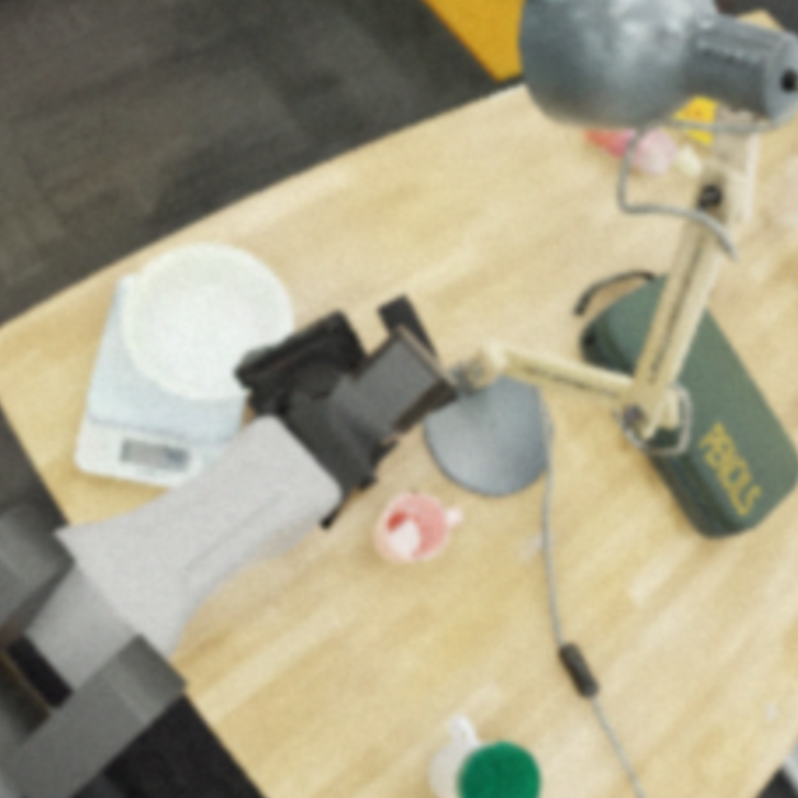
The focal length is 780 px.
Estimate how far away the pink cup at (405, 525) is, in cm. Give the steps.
True span ≈ 6.6 cm
Edges: (382, 515), (443, 542)
Span in the image = √((443 - 382)² + (542 - 515)²) = 67 px
Distance from the camera = focal length · true span / span in the image = 780 · 6.6 / 67 = 76.8 cm
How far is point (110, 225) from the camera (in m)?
1.497
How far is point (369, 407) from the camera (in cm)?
49.0
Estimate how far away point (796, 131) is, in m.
1.219
